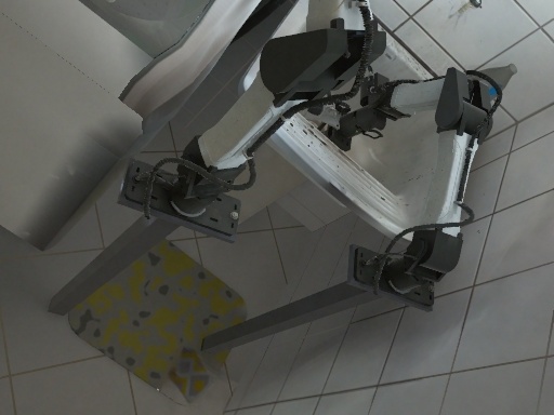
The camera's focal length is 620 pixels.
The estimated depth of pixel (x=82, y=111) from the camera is 113 cm.
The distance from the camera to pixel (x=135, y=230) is 116 cm.
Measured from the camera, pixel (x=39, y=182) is 140 cm away.
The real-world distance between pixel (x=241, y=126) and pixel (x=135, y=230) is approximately 42 cm.
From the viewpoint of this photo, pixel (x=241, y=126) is 83 cm away.
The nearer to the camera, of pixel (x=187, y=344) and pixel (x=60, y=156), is pixel (x=60, y=156).
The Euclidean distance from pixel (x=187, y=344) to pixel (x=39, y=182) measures 71 cm.
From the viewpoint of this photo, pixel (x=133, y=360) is 175 cm away.
